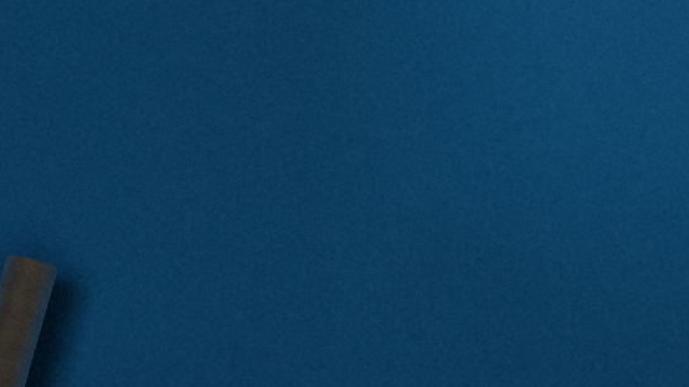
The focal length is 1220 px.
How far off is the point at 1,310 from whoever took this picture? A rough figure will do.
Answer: I'd say 14 cm.
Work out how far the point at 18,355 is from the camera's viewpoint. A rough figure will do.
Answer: It's about 14 cm away.
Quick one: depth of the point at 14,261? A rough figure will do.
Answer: Looks like 14 cm.
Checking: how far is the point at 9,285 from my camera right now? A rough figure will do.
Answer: Looks like 14 cm.
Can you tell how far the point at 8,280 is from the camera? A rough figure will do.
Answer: Maybe 14 cm.
